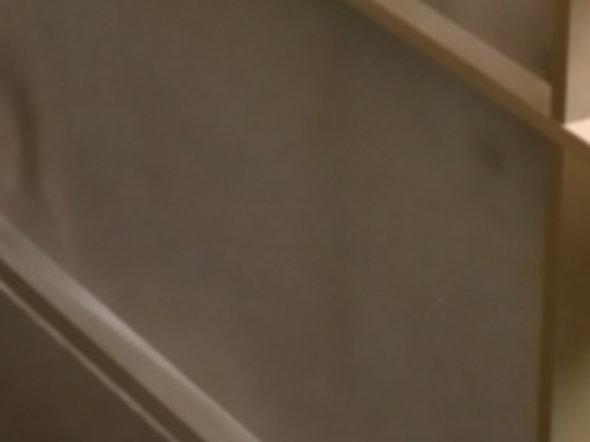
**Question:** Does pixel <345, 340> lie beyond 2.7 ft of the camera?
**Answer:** yes

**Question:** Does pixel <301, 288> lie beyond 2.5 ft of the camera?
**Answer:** yes

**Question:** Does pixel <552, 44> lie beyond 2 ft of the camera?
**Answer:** yes

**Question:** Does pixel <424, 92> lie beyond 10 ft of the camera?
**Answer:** no

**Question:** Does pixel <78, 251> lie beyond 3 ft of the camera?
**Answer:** yes

